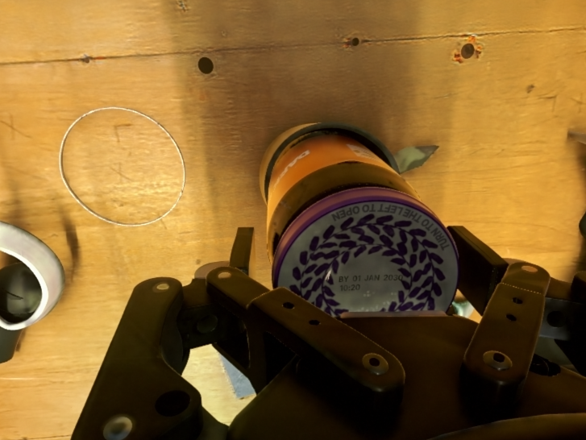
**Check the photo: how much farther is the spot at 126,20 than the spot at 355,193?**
0.087 m

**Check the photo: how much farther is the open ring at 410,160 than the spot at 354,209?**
0.118 m

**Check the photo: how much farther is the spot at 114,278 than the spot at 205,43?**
0.055 m

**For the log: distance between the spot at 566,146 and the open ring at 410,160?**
0.111 m

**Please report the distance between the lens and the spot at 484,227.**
0.269 m

